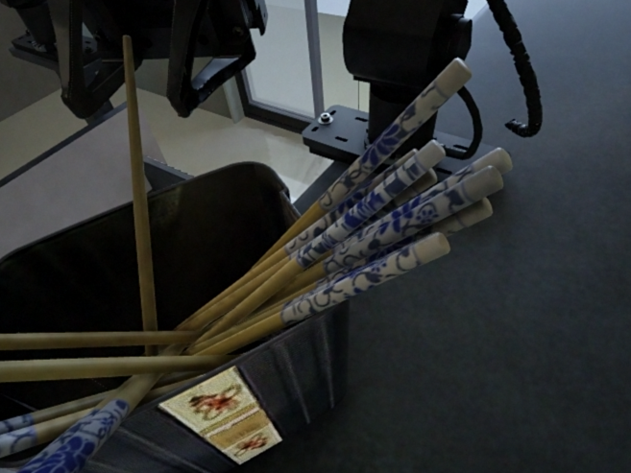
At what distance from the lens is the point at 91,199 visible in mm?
633

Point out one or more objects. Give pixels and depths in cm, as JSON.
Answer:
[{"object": "chopstick", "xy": [129, 58], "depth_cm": 19.0}]

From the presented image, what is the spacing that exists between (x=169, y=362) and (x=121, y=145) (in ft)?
1.96

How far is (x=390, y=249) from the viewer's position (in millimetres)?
130

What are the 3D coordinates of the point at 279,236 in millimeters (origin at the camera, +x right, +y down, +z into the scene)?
(-24, 2, 250)

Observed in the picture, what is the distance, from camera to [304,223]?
0.17 metres

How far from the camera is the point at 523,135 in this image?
13.88 inches

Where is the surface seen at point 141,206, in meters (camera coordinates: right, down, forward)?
(-0.088, -0.014, 0.194)

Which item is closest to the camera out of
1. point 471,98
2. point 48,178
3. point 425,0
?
point 425,0

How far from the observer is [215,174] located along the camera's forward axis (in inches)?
8.35

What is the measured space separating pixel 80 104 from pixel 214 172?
70 millimetres

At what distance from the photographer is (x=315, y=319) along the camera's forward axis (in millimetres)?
143

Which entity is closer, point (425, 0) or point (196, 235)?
point (196, 235)

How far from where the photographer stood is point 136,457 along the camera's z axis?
0.14 meters

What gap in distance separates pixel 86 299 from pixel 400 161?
195 millimetres

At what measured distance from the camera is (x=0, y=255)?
54.2 cm

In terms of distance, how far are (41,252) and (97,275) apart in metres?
0.03

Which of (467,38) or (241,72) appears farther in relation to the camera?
(241,72)
